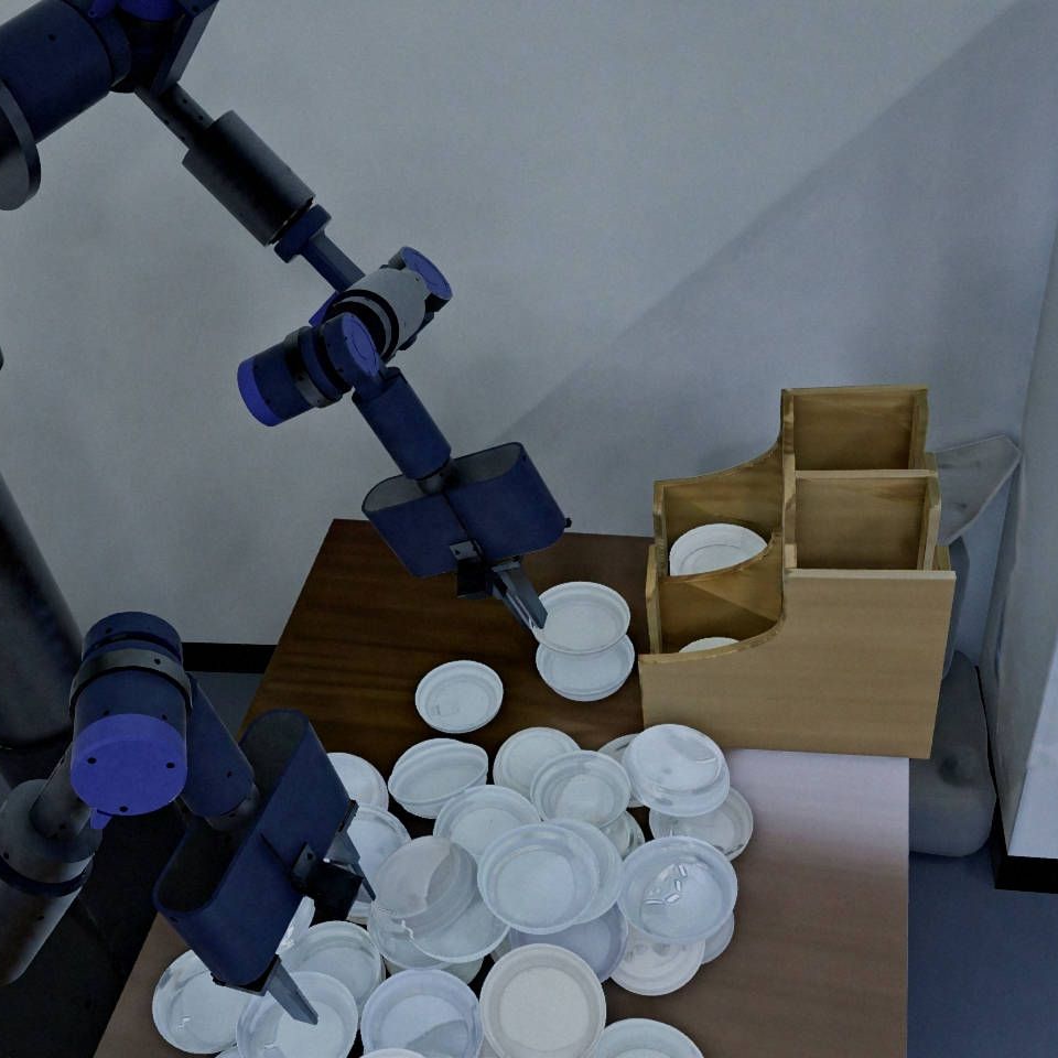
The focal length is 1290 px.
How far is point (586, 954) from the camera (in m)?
0.974
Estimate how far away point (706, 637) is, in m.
1.179
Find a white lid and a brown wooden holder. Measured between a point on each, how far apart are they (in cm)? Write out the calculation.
White lid: pixel (569, 779), depth ≈ 108.0 cm
Brown wooden holder: pixel (822, 505), depth ≈ 104.3 cm
Difference in the image plane ≈ 30.3 cm
Depth difference = 108.0 - 104.3 = 3.7 cm
Total distance = √(difference in the image plane² + depth difference²) = √(30.3² + 3.7²) = 30.5 cm
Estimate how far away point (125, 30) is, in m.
1.235
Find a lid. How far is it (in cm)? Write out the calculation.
Position in the image: (420, 873)
Edge pixels: (380, 929), (462, 846)
Span in pixels = √((462 - 380)² + (929 - 846)²) = 117 px
Actual span ≈ 8.9 cm
Depth = focal length · actual span / span in pixels = 1290 · 8.9 / 117 = 98.1 cm
